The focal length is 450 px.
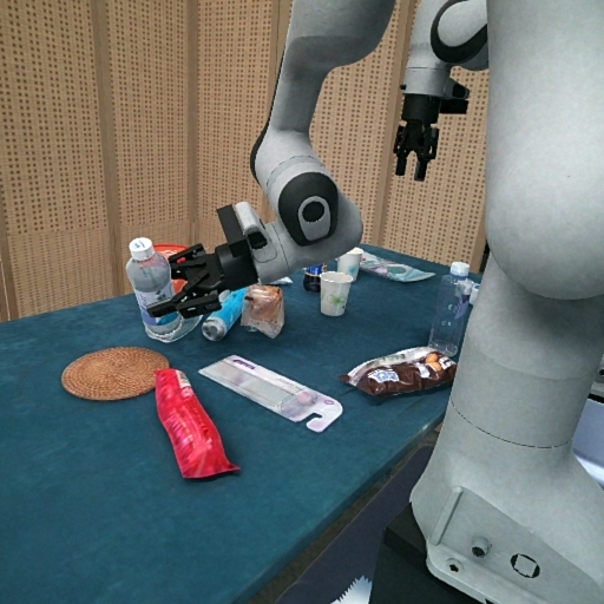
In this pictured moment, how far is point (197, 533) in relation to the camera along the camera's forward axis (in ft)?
1.502

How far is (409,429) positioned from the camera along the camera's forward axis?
64.7 cm

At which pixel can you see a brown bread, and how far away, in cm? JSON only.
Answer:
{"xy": [258, 306], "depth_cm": 90.3}

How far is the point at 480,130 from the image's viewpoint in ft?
5.448

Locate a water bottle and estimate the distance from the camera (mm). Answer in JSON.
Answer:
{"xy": [146, 280], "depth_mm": 631}

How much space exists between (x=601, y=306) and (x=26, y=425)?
662mm

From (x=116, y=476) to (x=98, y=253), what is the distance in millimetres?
1486

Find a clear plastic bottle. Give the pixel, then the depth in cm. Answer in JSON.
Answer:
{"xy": [454, 282], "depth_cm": 81.5}

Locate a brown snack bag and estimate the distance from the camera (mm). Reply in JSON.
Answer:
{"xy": [382, 383], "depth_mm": 695}

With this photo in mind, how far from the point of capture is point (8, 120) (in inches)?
53.90

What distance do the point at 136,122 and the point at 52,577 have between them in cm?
179.5

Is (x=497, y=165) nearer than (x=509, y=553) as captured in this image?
Yes

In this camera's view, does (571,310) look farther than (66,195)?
No

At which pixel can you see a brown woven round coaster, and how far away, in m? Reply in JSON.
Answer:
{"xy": [80, 375], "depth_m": 0.693}

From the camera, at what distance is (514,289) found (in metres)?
0.407

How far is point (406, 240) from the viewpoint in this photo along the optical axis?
197.8 centimetres

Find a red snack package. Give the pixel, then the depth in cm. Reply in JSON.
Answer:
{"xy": [174, 394], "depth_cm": 62.6}

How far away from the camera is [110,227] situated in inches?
72.69

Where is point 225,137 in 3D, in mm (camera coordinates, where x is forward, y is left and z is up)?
(2023, 339, 734)

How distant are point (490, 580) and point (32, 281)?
5.354 feet

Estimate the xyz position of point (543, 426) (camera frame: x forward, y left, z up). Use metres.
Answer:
(0.376, -0.200, -0.103)

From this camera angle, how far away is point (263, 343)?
85.8cm

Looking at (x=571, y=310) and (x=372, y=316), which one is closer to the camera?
(x=571, y=310)
